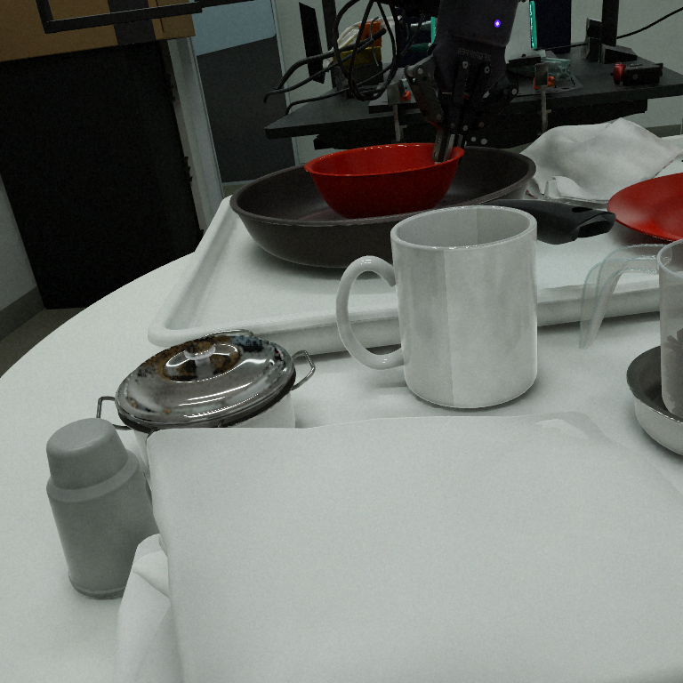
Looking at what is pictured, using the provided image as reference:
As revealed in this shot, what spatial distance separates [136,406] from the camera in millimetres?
356

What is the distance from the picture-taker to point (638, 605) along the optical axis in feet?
0.572

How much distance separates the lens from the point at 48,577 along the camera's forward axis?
31.6cm

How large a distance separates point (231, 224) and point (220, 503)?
621mm

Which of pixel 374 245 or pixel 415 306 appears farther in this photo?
pixel 374 245

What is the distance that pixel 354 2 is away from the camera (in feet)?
2.443

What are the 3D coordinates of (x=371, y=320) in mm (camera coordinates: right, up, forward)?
(21, 14, 477)

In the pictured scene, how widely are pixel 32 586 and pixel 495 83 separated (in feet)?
2.050

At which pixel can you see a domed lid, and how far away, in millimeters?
(171, 381), 363 millimeters

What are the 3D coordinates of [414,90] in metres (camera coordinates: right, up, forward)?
(0.073, 0.251, 0.688)

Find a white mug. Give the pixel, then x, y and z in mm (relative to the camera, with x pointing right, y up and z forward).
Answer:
(474,277), at (70, 33, 362)

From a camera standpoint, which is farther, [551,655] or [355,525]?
[355,525]

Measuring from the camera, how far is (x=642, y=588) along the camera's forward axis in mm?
180

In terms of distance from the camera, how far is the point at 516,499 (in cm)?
21.9

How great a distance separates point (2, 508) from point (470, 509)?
0.275m

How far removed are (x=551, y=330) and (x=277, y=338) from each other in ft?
0.627

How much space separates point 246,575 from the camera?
18.7cm

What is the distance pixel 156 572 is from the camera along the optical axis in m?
0.250
